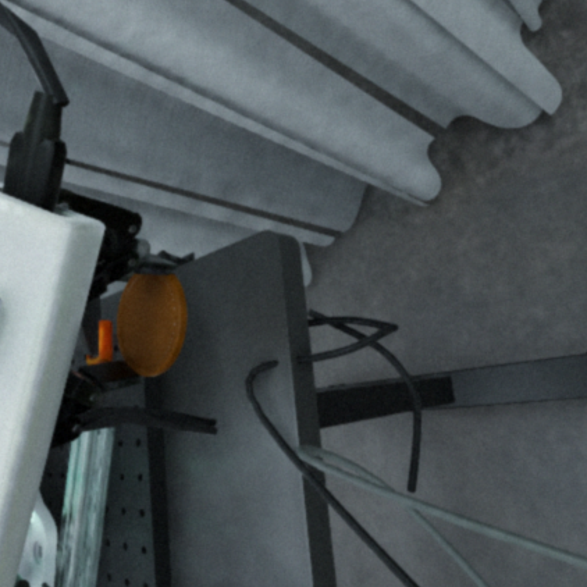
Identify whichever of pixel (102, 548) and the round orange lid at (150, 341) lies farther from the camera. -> Pixel (102, 548).
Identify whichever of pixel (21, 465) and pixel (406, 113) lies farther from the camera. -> Pixel (406, 113).
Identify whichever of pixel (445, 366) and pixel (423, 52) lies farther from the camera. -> Pixel (445, 366).
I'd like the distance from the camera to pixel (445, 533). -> 45.1 in.
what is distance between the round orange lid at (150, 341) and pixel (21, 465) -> 7.1 in.
